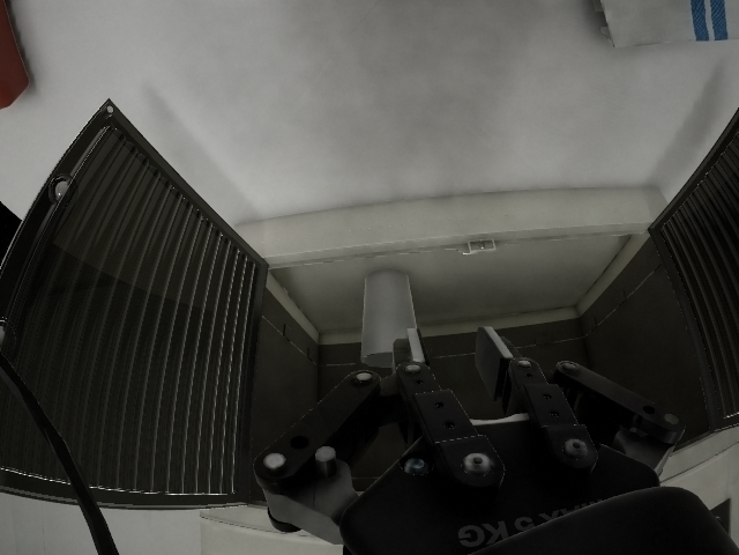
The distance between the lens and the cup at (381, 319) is 349mm.
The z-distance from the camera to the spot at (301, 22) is 154mm.
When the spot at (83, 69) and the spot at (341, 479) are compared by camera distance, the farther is the spot at (83, 69).
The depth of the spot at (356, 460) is 101mm.
